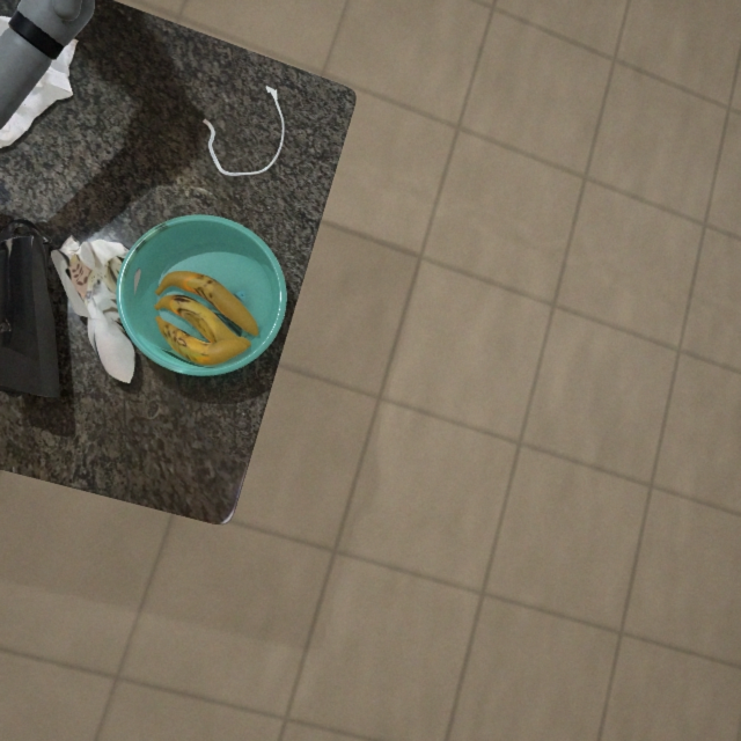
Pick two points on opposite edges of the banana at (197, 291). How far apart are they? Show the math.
Actual size ≈ 15.4 cm
Edge pixels: (164, 277), (251, 314)
Apparent size = √((251 - 164)² + (314 - 277)²) = 95 px
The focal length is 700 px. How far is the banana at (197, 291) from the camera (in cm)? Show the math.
Distance = focal length × actual size / apparent size = 700 × 15.4 / 95 = 113.5 cm
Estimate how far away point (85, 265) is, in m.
1.115
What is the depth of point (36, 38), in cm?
85.9
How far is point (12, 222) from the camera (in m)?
1.118
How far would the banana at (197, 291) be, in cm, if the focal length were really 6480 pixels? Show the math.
Distance = focal length × actual size / apparent size = 6480 × 15.4 / 95 = 1050.4 cm
